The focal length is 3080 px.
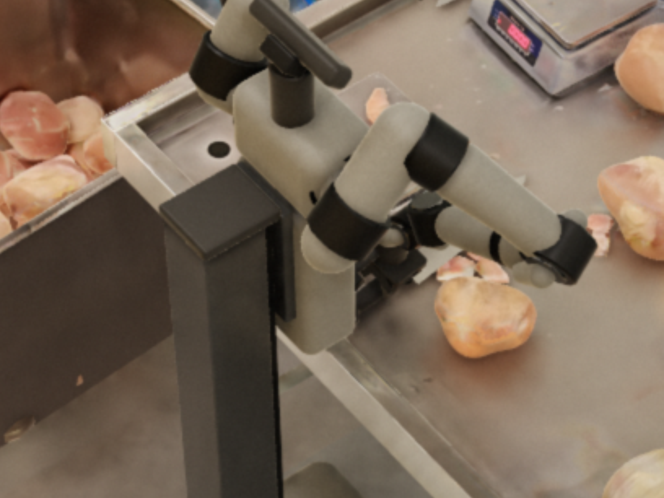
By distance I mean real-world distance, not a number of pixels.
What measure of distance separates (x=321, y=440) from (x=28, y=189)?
67.0 cm

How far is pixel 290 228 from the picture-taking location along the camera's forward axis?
4.096 m

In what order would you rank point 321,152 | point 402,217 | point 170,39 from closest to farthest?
point 321,152
point 402,217
point 170,39

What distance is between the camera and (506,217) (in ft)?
12.999

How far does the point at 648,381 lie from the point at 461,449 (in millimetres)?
296

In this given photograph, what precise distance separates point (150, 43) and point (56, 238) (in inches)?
21.23

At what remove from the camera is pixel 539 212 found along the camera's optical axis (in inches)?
156.67

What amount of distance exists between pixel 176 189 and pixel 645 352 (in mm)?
742

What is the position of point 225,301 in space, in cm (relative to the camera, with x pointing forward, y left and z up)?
(412.4, 14.3, -7.1)

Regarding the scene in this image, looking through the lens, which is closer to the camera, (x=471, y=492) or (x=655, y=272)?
(x=471, y=492)

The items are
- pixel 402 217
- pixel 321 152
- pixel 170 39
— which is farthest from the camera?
pixel 170 39

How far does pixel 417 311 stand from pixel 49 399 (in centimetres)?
94.3

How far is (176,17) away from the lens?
5198 mm

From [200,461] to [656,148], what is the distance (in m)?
0.864

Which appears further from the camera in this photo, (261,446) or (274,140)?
(261,446)

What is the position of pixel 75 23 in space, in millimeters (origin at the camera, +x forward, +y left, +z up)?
(5494, 458, 403)

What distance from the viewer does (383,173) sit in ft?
12.905

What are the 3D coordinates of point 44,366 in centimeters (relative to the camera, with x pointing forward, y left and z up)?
(512.7, 47.9, -19.7)

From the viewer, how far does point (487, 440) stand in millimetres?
4335

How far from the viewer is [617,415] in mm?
4360

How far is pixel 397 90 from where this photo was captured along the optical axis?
4634mm

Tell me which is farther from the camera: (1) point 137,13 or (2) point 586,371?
(1) point 137,13

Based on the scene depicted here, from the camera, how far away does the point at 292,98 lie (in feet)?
13.053
